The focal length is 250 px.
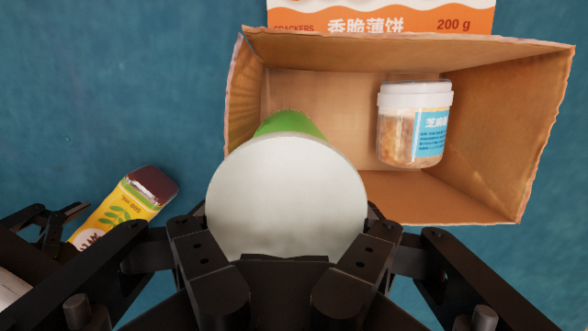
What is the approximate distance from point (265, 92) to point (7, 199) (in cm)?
40.6

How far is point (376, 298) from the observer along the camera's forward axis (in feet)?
0.23

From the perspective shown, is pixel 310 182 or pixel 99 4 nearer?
pixel 310 182

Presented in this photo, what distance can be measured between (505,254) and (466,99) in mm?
276

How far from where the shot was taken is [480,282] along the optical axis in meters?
0.07

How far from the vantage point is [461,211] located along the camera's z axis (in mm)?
224

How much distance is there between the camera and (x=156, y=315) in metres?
0.06

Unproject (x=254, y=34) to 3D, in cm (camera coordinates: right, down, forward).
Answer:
(-2.7, -9.0, 17.0)

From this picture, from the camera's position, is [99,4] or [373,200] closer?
[373,200]

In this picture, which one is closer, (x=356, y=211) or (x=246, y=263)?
(x=246, y=263)

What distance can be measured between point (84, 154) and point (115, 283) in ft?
1.13

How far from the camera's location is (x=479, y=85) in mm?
245

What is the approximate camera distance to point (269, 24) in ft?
0.82

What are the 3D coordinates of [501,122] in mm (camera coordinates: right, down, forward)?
(185, -38, 222)

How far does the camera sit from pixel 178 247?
8.0 centimetres

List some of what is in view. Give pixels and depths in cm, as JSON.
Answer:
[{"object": "clear jar", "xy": [409, 129], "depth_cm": 25.3}]

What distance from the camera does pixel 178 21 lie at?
0.29 meters

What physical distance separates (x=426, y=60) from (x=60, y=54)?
41.6 centimetres
